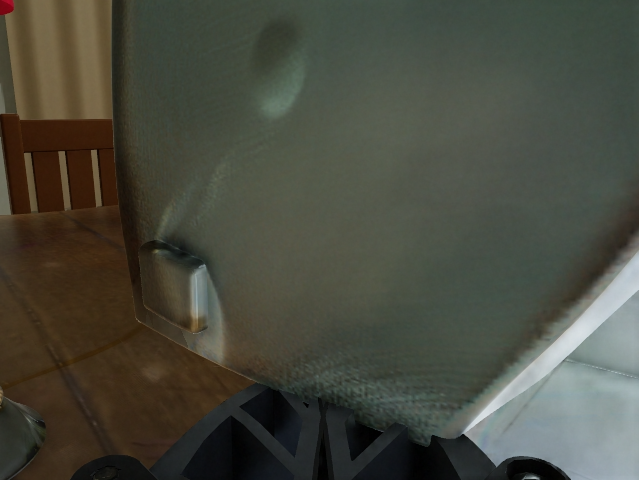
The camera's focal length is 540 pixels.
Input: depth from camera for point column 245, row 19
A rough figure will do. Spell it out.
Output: eight centimetres
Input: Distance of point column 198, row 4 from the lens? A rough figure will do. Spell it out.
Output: nine centimetres
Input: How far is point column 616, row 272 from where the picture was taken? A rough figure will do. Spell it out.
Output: six centimetres
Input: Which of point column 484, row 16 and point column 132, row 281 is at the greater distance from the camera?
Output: point column 132, row 281
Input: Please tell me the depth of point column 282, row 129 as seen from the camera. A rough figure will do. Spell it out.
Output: eight centimetres
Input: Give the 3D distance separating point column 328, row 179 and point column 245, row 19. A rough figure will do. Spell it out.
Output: three centimetres
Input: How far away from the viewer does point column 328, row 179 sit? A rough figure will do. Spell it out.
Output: eight centimetres
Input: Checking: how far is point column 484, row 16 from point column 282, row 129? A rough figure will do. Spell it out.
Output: three centimetres
